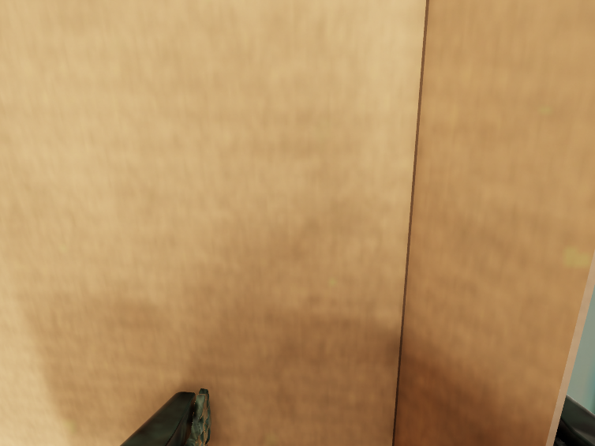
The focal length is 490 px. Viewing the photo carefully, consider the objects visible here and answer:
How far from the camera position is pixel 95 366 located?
11.3 centimetres

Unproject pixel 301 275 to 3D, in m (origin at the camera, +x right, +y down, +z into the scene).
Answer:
(0.001, 0.010, 0.093)

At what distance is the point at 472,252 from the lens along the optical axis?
0.246 feet

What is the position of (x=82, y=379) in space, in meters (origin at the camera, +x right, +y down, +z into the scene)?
(-0.050, 0.037, 0.116)

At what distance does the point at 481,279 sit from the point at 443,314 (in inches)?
0.46

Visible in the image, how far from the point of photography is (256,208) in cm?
8.9

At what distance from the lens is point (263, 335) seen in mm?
100

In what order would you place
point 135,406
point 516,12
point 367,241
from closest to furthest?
point 516,12
point 367,241
point 135,406

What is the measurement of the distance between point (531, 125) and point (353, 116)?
0.027 metres

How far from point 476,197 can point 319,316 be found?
0.129 ft

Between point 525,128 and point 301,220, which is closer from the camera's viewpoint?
point 525,128

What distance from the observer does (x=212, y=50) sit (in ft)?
0.259

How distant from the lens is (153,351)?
0.108m

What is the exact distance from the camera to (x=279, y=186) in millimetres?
86

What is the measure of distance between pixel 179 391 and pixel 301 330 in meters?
0.035

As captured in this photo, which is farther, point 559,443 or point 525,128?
point 559,443

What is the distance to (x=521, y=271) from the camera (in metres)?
0.069

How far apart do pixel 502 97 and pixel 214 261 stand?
58 mm

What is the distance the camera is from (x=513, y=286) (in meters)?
0.070

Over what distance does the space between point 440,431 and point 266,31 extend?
0.077 meters

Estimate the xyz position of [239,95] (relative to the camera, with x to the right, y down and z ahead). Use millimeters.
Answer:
(-10, -21, 81)

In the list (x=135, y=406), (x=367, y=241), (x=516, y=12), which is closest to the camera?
(x=516, y=12)

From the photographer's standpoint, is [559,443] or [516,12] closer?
[516,12]
